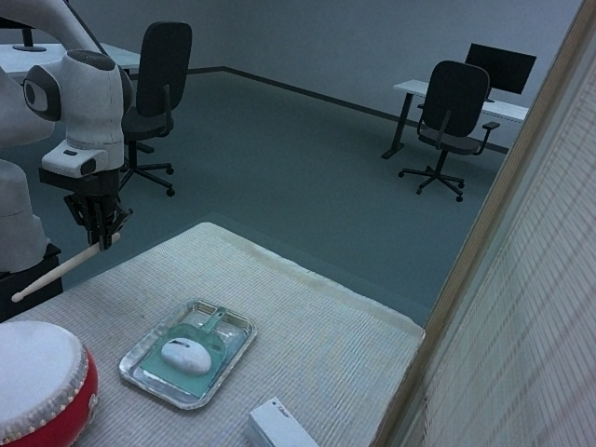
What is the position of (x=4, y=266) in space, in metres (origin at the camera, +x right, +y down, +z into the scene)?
(-0.668, 0.098, 0.938)

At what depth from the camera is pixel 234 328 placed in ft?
3.00

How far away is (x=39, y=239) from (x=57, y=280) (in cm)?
12.1

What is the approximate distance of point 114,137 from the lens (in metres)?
0.68

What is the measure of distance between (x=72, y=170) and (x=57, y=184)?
53 mm

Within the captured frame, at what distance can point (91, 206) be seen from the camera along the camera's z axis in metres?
0.75

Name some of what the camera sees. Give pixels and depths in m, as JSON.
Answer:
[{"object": "white computer mouse", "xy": [180, 354], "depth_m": 0.784}, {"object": "green dustpan", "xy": [153, 358], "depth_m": 0.808}, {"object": "wooden drumstick", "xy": [68, 265], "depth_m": 0.714}]

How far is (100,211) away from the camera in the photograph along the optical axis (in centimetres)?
73.9

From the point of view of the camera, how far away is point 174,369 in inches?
31.24

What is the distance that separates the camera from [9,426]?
20.86 inches

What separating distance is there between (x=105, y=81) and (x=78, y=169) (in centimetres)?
14.3

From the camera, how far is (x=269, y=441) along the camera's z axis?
2.113 ft

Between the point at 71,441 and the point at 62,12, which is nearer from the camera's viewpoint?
the point at 71,441

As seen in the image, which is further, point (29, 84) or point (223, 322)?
point (223, 322)

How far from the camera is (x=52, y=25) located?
760 millimetres

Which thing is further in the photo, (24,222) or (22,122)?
(24,222)

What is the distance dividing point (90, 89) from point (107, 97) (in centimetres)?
2.5

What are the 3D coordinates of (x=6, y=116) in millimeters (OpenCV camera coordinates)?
(-579, -212, 821)
